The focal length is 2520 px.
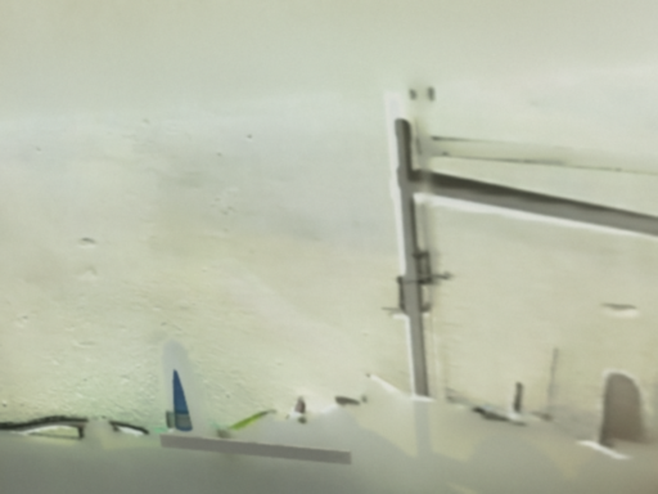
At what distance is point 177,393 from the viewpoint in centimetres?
328.6

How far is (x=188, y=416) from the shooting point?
330.0 cm

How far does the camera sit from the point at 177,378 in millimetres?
3276

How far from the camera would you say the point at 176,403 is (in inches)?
129.72
